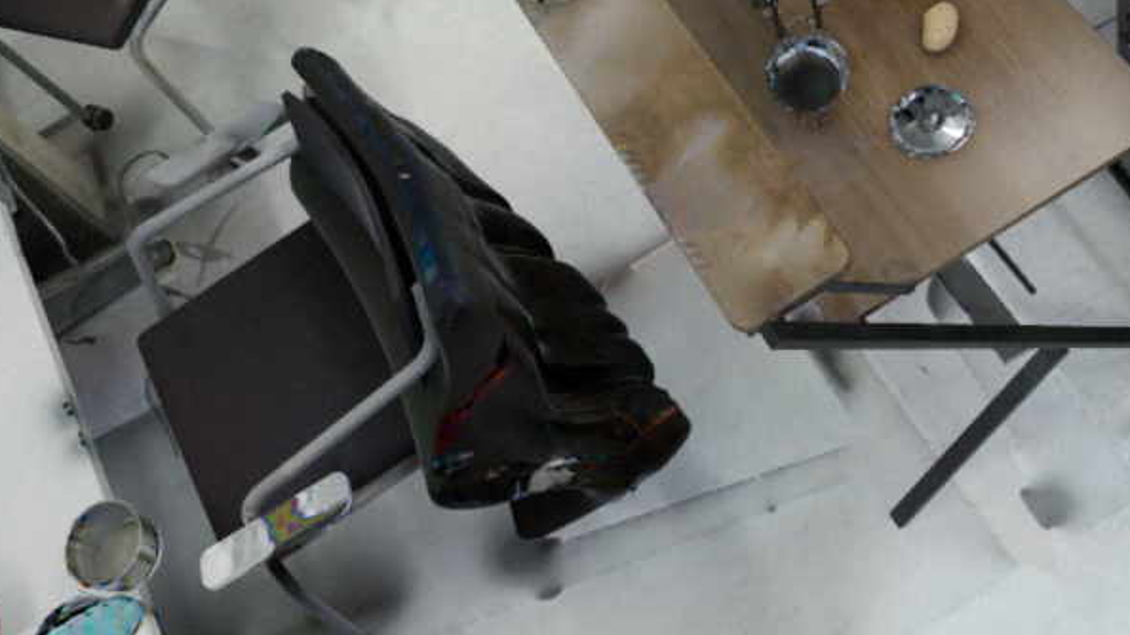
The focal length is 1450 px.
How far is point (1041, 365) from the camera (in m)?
1.965
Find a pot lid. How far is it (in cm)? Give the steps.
Pixel: (912, 124)
Endpoints: (888, 121), (974, 121)
Apparent span = 974 − 888 = 86 px
Physical span ≈ 9.7 cm
Distance from the camera = focal length × physical span / apparent span = 1450 × 9.7 / 86 = 163.5 cm
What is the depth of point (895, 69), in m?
1.745
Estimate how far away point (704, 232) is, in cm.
159.7
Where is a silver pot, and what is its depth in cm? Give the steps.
Pixel: (811, 59)
Endpoints: (770, 52), (844, 89)
Apparent span = √((844 − 770)² + (89 − 52)²) = 83 px
Physical span ≈ 9.7 cm
Distance from the camera = focal length × physical span / apparent span = 1450 × 9.7 / 83 = 169.5 cm
